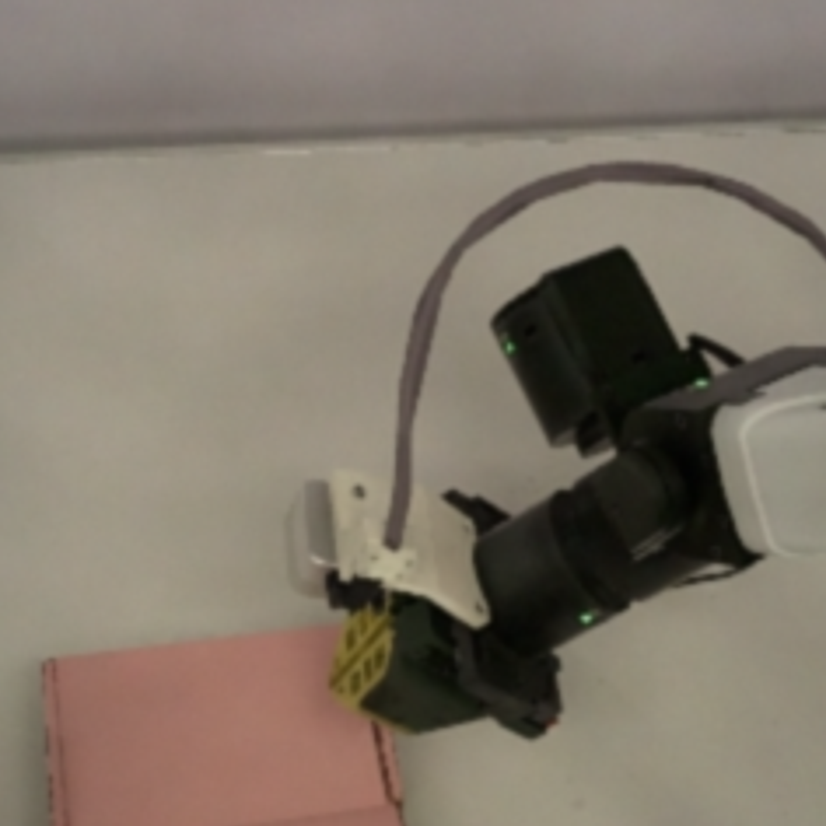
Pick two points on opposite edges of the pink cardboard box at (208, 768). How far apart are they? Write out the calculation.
Physical size: about 15.4 cm
Edges: (49, 782), (395, 752)
Apparent size = sqrt((395 - 49)^2 + (782 - 752)^2) = 347 px
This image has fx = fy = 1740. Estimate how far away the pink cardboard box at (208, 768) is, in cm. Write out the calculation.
Distance from the camera = focal length * physical size / apparent size = 1740 * 15.4 / 347 = 77.2 cm
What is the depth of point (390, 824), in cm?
77.0
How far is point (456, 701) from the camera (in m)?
0.743
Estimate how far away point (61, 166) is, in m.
1.051
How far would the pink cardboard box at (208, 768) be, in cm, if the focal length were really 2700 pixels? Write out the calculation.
Distance from the camera = focal length * physical size / apparent size = 2700 * 15.4 / 347 = 119.8 cm
